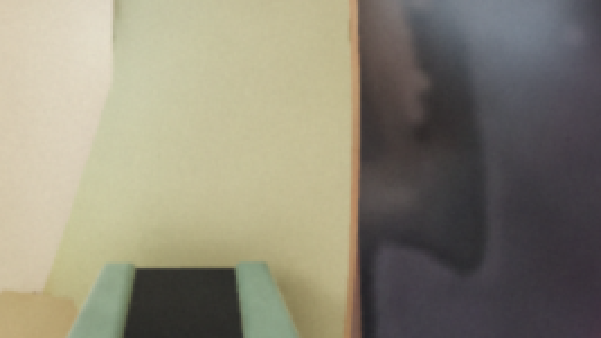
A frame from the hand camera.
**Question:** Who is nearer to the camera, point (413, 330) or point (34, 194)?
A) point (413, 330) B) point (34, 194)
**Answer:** B

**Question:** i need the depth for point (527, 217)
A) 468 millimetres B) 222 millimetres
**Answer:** B

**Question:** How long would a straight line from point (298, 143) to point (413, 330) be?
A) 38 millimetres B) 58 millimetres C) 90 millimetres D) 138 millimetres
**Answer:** D

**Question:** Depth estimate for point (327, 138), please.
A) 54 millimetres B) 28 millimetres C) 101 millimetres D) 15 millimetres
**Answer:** C

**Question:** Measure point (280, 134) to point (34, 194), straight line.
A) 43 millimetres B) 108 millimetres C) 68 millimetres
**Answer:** A

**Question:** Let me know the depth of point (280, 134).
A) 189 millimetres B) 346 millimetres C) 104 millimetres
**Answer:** C

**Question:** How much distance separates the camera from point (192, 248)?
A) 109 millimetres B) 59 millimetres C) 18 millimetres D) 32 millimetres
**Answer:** A

